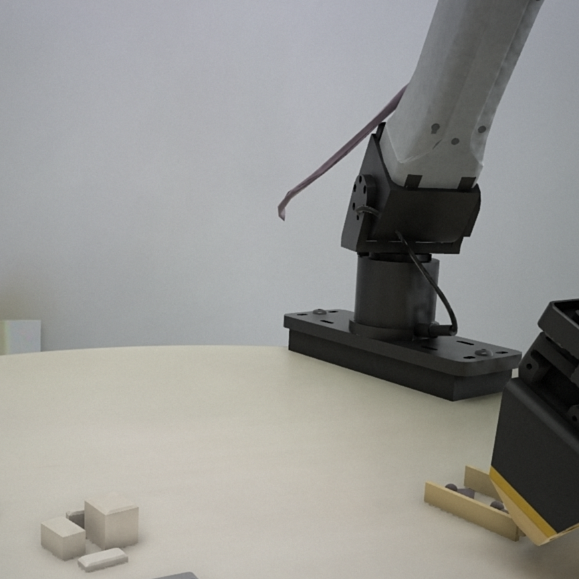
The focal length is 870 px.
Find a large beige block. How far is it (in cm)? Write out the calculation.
Location: (115, 513)
Edge pixels: (84, 521), (138, 521)
Apparent size = 138 − 84 = 54 px
Actual size ≈ 2.4 cm
Distance from the camera = focal length × actual size / apparent size = 870 × 2.4 / 54 = 38.7 cm
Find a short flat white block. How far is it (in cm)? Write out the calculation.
Location: (110, 554)
Edge pixels: (79, 565), (125, 553)
Apparent size = √((125 − 79)² + (565 − 553)²) = 48 px
Actual size ≈ 1.8 cm
Distance from the camera = focal length × actual size / apparent size = 870 × 1.8 / 48 = 32.6 cm
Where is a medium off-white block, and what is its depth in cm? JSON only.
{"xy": [71, 535], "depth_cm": 34.4}
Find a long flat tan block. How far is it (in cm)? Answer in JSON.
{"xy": [482, 514], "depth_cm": 39.1}
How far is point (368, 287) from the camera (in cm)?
65.7
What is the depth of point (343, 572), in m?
0.34
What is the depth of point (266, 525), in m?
0.39
